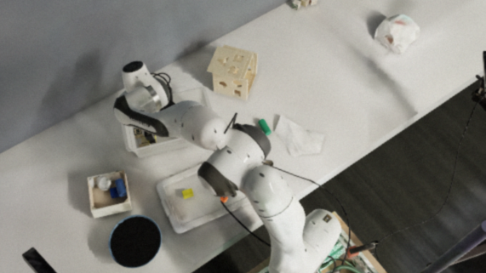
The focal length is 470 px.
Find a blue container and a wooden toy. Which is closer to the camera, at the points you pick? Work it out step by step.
Blue container: pixel (130, 238), depth ≈ 153.7 cm
Wooden toy: pixel (215, 64), depth ≈ 180.3 cm
Depths: 153.7 < 180.3
Closer: blue container
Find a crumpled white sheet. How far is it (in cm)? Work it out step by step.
Pixel: (294, 136)
Edges: (274, 129), (320, 150)
Size in pixels = √((320 − 274)² + (150 − 129)²) = 51 px
Physical size ≈ 18.6 cm
Depth = focal length × physical size ÷ size in pixels = 470 × 18.6 ÷ 51 = 171.4 cm
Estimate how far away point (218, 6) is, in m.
1.90
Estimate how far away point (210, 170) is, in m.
1.19
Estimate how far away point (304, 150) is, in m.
1.74
